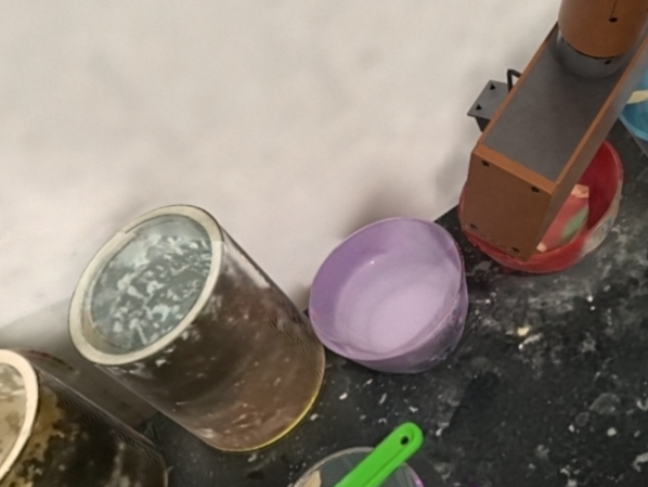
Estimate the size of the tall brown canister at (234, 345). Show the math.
Real size: about 18.3 cm
Edge pixels: (96, 251), (314, 400)
Apparent size = sqrt((314 - 96)^2 + (400 - 251)^2) = 264 px
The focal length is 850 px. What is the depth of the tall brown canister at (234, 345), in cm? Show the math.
Distance = focal length * real size / apparent size = 850 * 18.3 / 264 = 58.9 cm
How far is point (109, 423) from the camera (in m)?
0.61
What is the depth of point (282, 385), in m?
0.59
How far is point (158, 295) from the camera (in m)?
0.64
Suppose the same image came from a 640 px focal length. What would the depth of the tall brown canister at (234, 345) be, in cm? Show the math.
Distance = focal length * real size / apparent size = 640 * 18.3 / 264 = 44.4 cm
